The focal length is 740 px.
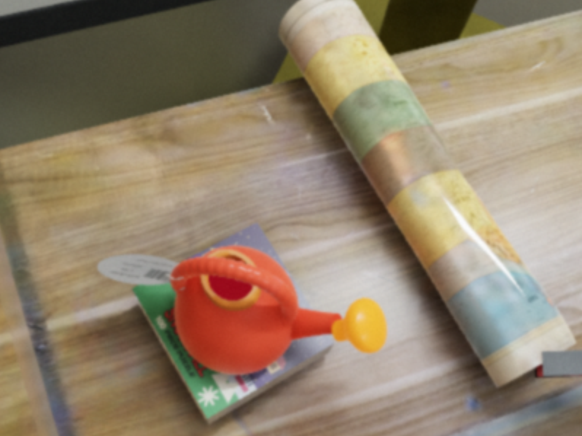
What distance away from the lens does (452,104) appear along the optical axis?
0.940 m

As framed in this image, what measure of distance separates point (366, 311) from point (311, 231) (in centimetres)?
21.4

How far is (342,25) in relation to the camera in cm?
84.9

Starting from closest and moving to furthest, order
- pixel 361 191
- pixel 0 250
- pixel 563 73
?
pixel 0 250
pixel 361 191
pixel 563 73

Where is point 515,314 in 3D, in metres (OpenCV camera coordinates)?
(0.226, 0.097, 0.733)

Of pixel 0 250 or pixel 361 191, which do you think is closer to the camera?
pixel 0 250

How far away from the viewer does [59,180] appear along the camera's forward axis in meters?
0.856

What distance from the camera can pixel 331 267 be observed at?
2.762 feet

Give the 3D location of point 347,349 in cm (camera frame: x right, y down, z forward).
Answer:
(6.3, 14.5, 80.6)

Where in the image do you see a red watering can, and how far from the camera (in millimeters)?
(212, 304), 665 millimeters

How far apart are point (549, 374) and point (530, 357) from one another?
3.4 cm

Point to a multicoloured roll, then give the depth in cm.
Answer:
(371, 129), 81.4 cm

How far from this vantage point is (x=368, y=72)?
2.720 feet

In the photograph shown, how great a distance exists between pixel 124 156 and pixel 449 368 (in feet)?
1.453

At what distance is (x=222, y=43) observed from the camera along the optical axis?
198.7 centimetres

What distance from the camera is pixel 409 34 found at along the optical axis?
1392 millimetres

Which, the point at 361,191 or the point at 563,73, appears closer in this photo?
the point at 361,191

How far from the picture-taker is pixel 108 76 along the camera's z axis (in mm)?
1920

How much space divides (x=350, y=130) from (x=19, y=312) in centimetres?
40.9
